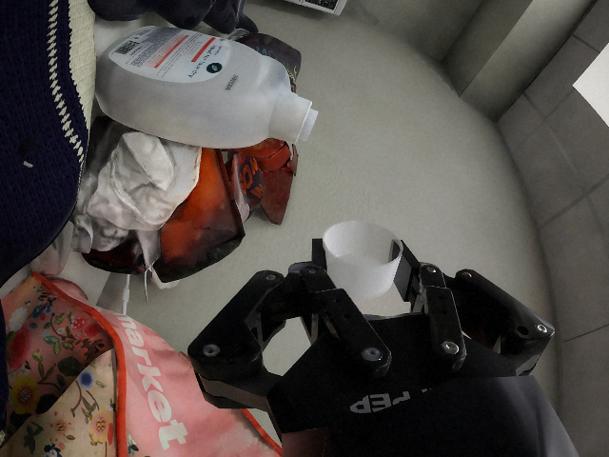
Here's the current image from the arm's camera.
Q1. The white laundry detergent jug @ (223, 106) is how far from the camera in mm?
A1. 260

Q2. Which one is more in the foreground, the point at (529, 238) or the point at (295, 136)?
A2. point at (295, 136)

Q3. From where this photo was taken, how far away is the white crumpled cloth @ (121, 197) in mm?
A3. 282

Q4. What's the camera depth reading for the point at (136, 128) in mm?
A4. 275

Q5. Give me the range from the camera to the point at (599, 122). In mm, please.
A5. 763

